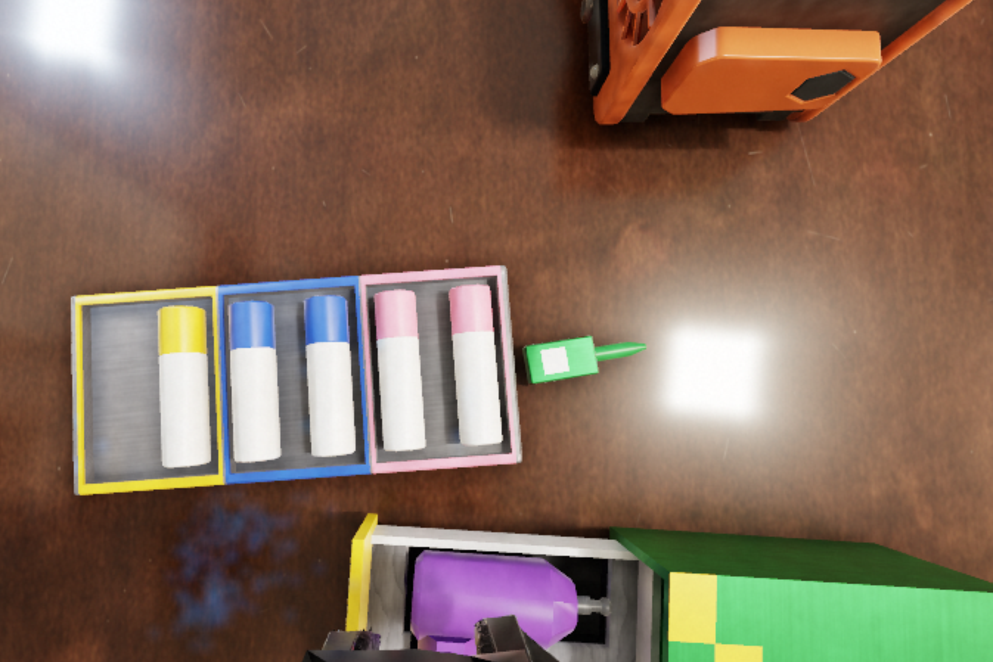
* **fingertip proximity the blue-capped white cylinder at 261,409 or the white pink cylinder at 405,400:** The white pink cylinder.
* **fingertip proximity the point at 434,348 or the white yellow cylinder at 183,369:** The point at 434,348.
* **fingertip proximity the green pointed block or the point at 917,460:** The green pointed block.
